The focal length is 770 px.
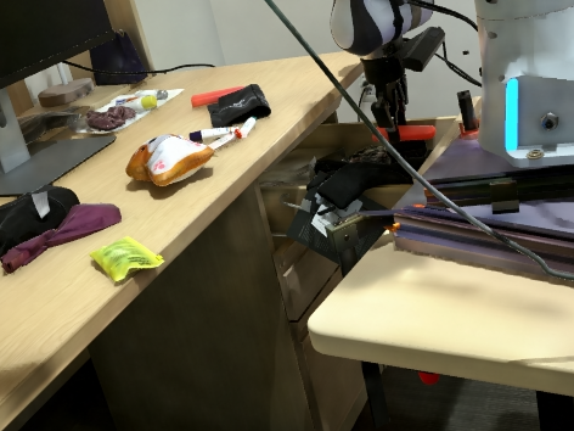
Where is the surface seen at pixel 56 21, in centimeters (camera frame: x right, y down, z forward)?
(-40.9, -34.4, 133.9)

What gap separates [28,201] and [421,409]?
104.9cm

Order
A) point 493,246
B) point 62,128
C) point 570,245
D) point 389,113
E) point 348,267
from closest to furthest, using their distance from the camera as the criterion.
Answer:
point 570,245
point 493,246
point 348,267
point 389,113
point 62,128

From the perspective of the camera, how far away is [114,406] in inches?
71.35

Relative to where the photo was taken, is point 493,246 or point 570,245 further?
point 493,246

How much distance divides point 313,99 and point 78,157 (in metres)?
0.425

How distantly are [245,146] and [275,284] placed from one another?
1.051 ft

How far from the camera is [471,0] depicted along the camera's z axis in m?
2.235

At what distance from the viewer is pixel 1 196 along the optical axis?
1239mm

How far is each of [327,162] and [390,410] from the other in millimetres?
684

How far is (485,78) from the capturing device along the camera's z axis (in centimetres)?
82.3

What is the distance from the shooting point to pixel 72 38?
4.502 feet

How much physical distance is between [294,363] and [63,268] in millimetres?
666

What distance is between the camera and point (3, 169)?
52.55 inches

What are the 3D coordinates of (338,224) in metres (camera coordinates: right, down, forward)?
(0.052, 0.009, 0.786)

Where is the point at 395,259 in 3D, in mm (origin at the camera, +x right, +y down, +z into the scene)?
(108, 44, 780)

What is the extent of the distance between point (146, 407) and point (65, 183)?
0.716 metres

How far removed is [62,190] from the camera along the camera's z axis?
1082mm

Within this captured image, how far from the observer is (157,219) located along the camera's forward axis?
39.86 inches

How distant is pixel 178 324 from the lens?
1589 millimetres

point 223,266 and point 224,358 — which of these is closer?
point 223,266

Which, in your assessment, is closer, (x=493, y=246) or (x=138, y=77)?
(x=493, y=246)

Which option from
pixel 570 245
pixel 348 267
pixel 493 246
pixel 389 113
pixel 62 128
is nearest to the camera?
pixel 570 245
